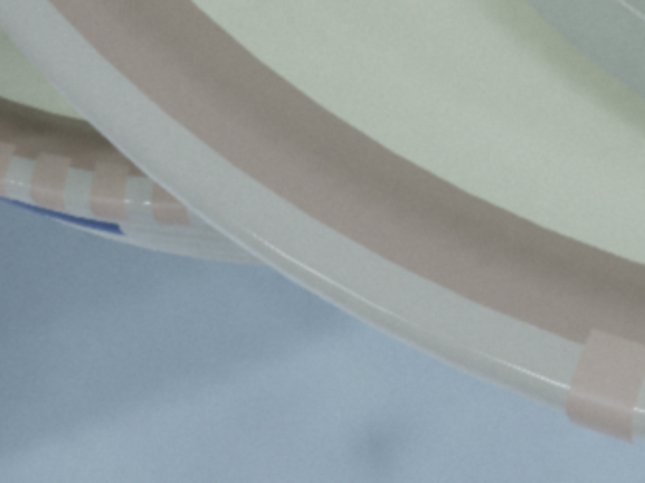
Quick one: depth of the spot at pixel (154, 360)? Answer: Approx. 66.4 centimetres
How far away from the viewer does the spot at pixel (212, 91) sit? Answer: Approx. 28.7 centimetres
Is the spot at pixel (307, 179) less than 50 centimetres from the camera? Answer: Yep
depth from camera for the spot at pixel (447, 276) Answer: Approx. 27.2 centimetres
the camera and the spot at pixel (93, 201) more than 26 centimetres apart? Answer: Yep
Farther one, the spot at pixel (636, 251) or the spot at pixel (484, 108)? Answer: The spot at pixel (484, 108)
